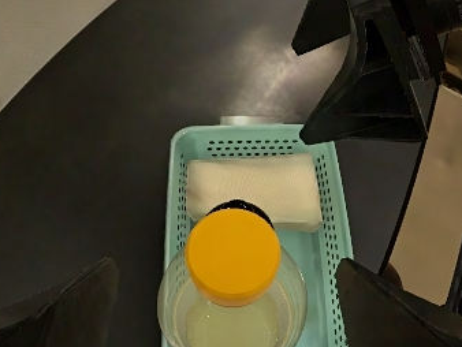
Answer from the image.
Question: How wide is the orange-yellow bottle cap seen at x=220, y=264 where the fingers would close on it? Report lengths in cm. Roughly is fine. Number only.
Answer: 3

